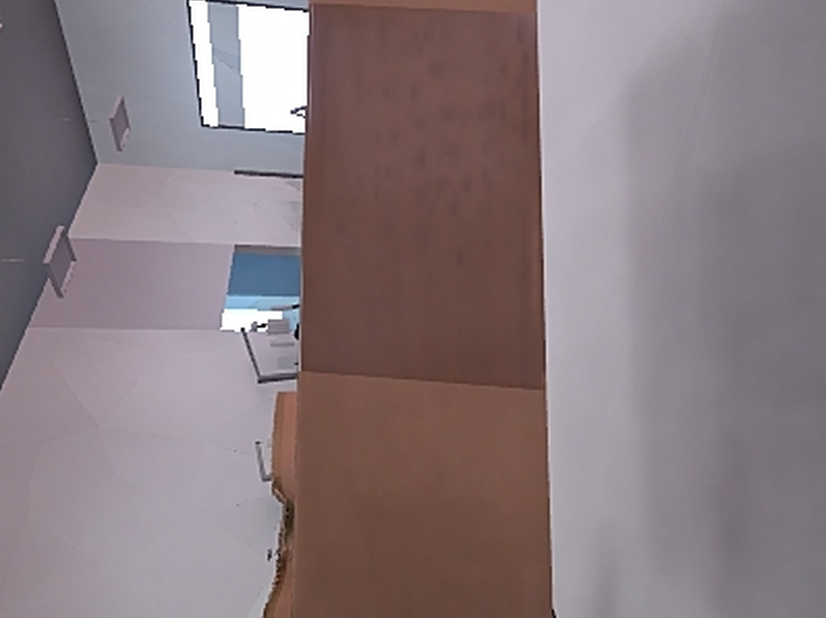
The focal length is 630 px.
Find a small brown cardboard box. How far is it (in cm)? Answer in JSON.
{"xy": [449, 54], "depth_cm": 13.1}
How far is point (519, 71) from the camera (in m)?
0.130
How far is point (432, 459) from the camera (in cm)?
12.0
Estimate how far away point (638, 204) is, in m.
0.335
